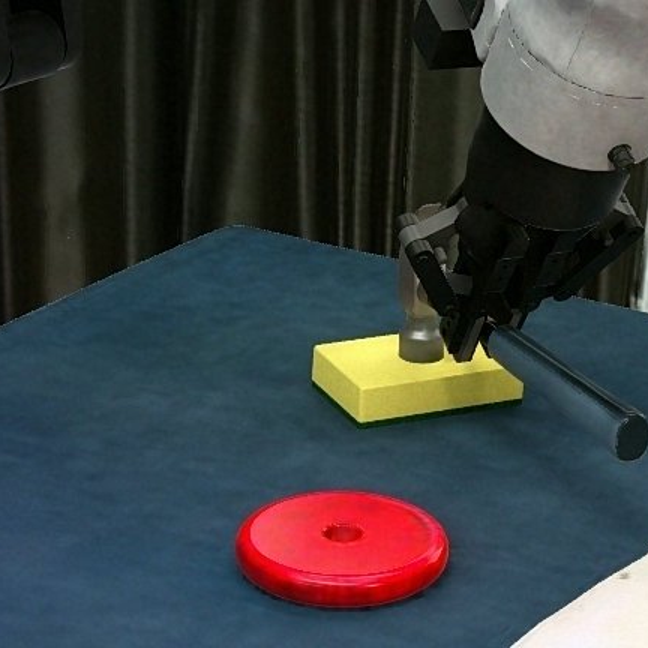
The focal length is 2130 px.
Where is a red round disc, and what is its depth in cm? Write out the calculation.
Pixel: (345, 567)
Edges: (235, 549), (448, 549)
Apparent span = 448 − 235 = 213 px
True span ≈ 9.5 cm
Depth = focal length × true span ÷ apparent span = 2130 × 9.5 ÷ 213 = 95.0 cm
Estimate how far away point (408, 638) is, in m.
0.914
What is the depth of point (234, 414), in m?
1.128
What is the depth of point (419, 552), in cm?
95.6
